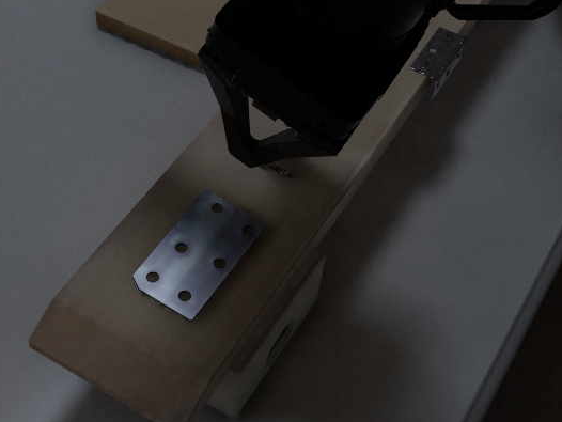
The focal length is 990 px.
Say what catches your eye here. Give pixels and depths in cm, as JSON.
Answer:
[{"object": "long light wooden plank", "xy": [106, 311], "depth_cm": 42.9}]

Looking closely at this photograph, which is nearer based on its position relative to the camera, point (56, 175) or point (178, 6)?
point (56, 175)

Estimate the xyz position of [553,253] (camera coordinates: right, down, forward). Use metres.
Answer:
(0.152, 0.024, 0.550)

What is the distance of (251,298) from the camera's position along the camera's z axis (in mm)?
439

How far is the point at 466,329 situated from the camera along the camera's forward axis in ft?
1.681

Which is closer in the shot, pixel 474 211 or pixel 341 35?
pixel 341 35

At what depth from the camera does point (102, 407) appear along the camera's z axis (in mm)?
469

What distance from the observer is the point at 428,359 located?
0.500 meters

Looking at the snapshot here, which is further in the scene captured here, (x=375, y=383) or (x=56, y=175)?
(x=56, y=175)

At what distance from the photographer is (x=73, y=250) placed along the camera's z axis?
1.716 feet

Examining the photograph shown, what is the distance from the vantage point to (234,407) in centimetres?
46.1

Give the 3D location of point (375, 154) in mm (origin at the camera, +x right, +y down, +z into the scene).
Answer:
(48, -29, 503)

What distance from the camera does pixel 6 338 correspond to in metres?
0.488

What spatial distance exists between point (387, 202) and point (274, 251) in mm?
124

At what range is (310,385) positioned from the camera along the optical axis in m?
0.485

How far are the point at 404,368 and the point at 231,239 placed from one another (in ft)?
0.376

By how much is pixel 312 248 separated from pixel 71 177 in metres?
0.160

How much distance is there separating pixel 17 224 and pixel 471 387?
0.253 m
